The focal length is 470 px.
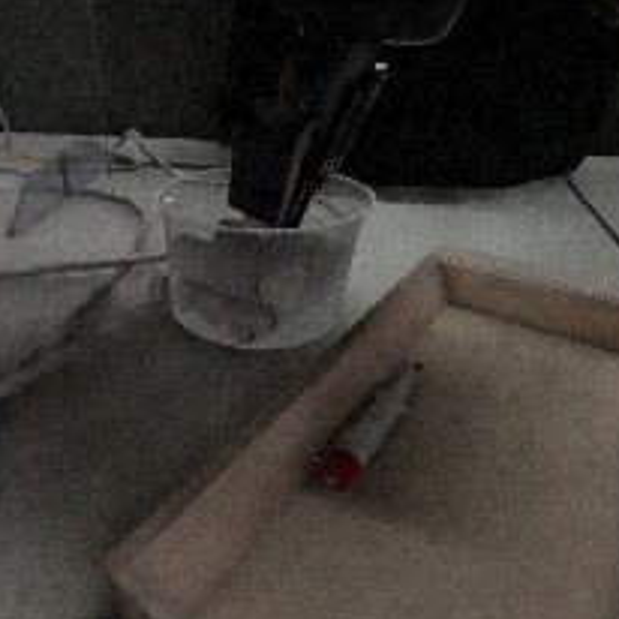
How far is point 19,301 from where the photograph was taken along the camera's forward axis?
268 mm

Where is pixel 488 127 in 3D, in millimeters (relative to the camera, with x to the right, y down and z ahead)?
(137, -167, 515)

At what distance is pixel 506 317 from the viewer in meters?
0.32

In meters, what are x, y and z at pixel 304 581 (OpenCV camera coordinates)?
(-0.007, 0.085, 0.159)

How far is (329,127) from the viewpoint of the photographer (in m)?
0.23

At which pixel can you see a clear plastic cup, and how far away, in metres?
(220, 268), 0.232 metres

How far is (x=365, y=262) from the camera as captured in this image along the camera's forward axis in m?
0.38

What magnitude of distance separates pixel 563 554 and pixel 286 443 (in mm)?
89

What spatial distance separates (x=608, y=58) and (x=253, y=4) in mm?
339

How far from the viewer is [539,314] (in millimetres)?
315

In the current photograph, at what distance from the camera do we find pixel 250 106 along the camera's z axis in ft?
0.62

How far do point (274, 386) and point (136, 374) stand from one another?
6.9 centimetres

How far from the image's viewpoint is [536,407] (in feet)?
0.85

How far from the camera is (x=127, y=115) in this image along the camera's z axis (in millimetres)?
724

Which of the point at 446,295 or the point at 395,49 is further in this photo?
the point at 395,49

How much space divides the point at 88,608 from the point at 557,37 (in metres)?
0.56
